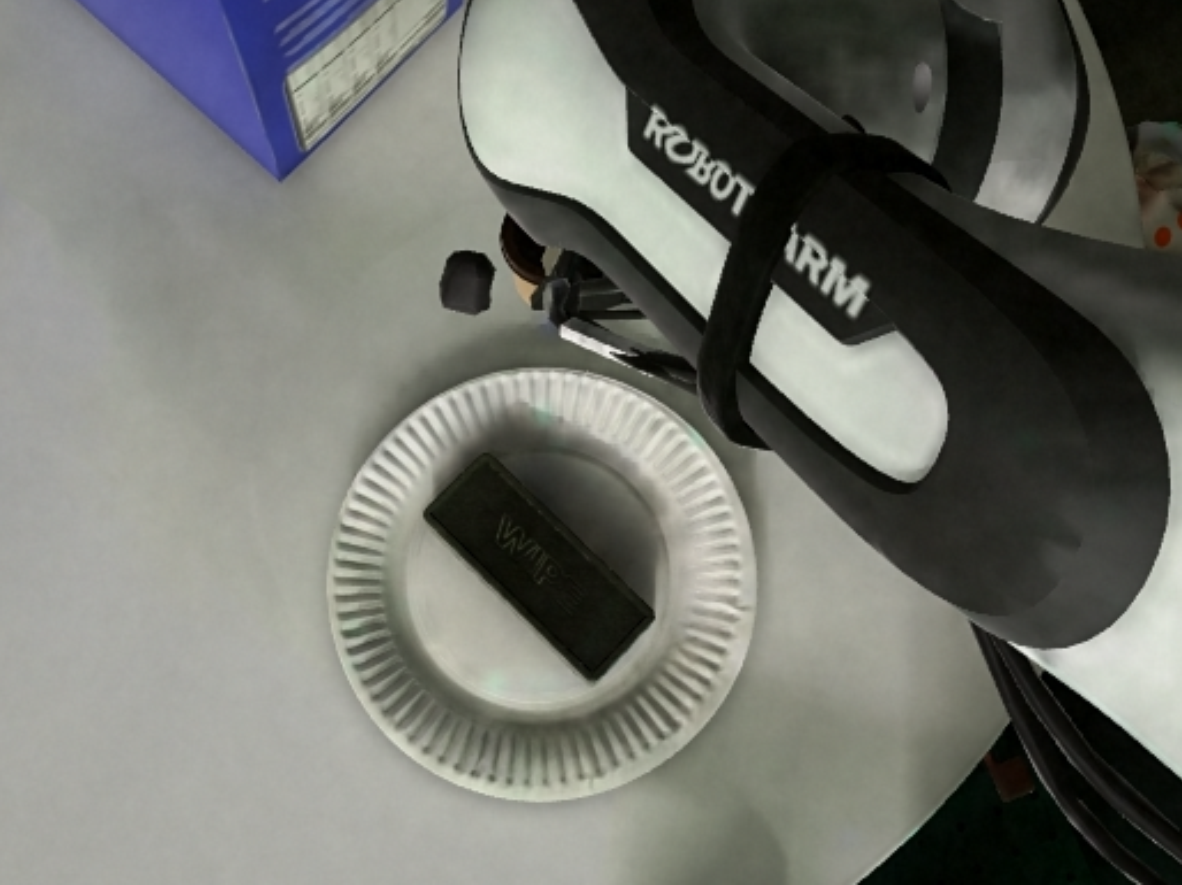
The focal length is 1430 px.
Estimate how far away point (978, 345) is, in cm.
24.2
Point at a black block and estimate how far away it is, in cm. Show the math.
Pixel: (525, 564)
Edge pixels: (450, 482), (625, 653)
Span in pixels = √((625 − 450)² + (653 − 482)²) = 245 px
Real span ≈ 12.6 cm
Distance = focal length × real span ÷ span in pixels = 1430 × 12.6 ÷ 245 = 73.5 cm
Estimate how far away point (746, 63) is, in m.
0.32
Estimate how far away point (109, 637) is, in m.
0.74
